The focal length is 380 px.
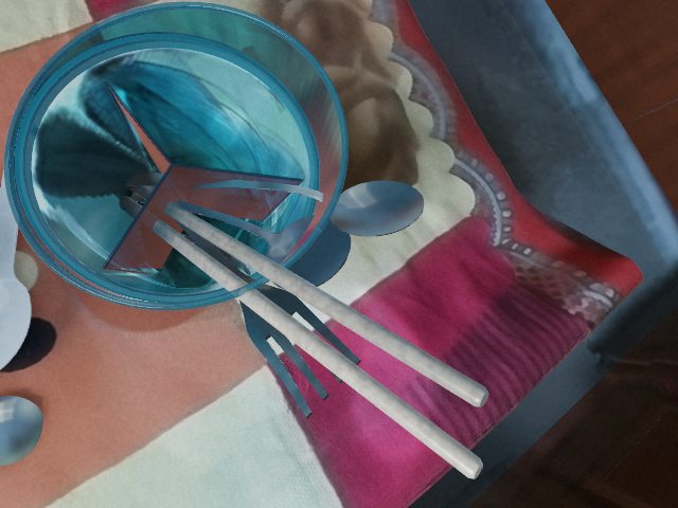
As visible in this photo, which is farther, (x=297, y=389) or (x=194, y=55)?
(x=194, y=55)

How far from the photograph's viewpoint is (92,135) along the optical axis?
0.194m

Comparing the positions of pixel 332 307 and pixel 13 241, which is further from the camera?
pixel 13 241

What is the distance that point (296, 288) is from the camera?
0.120 metres

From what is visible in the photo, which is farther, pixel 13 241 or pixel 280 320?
pixel 13 241

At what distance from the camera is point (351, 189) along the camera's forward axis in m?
0.171

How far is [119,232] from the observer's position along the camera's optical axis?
0.245 metres

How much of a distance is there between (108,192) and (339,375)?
0.202 m

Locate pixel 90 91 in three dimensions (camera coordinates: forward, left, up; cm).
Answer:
(17.5, 11.6, 7.6)

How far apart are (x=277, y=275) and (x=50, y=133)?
0.418ft

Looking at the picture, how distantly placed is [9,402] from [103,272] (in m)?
0.132

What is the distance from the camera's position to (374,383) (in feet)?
0.314

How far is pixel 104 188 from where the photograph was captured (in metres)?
0.223

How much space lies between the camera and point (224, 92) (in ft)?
0.670

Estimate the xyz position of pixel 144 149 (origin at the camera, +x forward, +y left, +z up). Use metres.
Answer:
(0.239, 0.124, 0.066)

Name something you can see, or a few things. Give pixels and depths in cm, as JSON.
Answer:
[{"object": "chopstick", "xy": [319, 302], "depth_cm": 11.2}, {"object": "steel spoon", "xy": [373, 211], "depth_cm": 16.5}, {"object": "steel fork", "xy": [260, 337], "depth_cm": 14.4}]

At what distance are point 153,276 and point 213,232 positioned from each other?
0.377 ft

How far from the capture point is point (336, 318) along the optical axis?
10.7 centimetres
